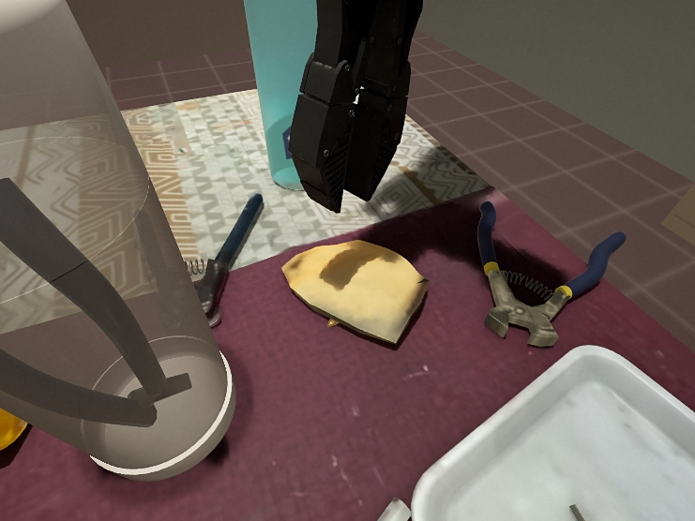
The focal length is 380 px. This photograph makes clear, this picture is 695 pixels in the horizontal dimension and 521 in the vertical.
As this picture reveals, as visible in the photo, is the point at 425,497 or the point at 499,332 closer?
the point at 425,497

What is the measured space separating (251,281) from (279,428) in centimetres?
14.7

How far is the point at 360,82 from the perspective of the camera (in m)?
0.22

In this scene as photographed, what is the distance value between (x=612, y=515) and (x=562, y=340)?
0.436 feet

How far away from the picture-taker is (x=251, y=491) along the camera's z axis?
25.0cm

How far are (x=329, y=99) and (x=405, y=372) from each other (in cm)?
21.5

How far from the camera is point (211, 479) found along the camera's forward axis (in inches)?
10.04

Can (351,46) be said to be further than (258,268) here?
No

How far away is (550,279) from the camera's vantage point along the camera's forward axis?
0.38 m

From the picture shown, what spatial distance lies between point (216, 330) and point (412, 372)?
173 mm

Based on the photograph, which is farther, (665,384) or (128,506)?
(665,384)

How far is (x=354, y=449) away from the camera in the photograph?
0.27 m

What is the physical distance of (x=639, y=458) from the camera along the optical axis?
0.26m

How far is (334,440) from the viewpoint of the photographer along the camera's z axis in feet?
0.90

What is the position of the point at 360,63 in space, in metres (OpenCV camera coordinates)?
(0.007, -0.109, 0.209)

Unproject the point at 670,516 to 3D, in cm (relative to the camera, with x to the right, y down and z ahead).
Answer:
(20.6, 16.4, 24.0)

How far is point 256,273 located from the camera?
1.250 ft
